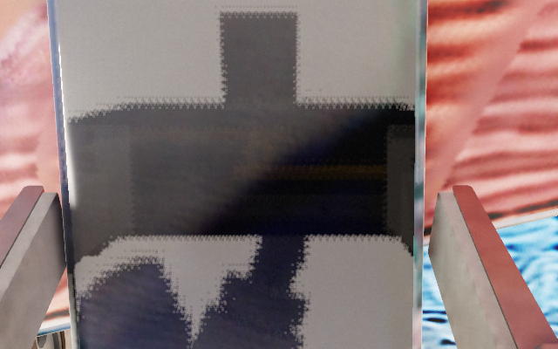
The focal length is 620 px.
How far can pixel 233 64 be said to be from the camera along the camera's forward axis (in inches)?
4.70

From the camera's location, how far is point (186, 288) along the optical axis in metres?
0.137

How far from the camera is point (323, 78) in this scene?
12.0 cm

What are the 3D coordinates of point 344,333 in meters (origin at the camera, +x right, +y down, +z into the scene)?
(0.015, 0.036, 0.141)

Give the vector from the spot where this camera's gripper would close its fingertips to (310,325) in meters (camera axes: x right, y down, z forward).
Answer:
(0.014, 0.023, 0.002)

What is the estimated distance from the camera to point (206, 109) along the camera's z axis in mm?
123

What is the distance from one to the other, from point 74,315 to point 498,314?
91mm

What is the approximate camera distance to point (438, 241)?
0.132 metres

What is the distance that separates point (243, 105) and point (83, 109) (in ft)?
0.104

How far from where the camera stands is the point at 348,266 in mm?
135

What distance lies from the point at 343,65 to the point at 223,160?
31mm

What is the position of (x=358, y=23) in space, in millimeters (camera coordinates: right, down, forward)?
(15, -28, 117)

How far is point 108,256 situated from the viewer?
0.134m

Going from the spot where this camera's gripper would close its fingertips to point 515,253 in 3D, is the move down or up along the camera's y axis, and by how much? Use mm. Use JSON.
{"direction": "down", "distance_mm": 37}

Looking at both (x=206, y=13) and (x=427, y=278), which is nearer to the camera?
(x=206, y=13)

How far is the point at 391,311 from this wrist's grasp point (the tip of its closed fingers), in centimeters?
3.8

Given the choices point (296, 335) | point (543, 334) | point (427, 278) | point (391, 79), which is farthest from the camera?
point (427, 278)

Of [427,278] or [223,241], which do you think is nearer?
[223,241]

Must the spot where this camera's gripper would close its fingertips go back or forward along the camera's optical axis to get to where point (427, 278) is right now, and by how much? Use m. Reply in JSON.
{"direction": "forward", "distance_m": 0.242}

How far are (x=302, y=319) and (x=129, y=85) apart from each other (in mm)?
64

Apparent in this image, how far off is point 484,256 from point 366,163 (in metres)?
0.029

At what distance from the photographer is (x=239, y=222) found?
0.131 metres

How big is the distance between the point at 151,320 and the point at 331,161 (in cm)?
5.5

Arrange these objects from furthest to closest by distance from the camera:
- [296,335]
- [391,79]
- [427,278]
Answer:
[427,278], [296,335], [391,79]

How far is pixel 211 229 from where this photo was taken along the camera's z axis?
132mm

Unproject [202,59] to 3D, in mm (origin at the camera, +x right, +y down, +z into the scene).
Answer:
(-15, -22, 119)
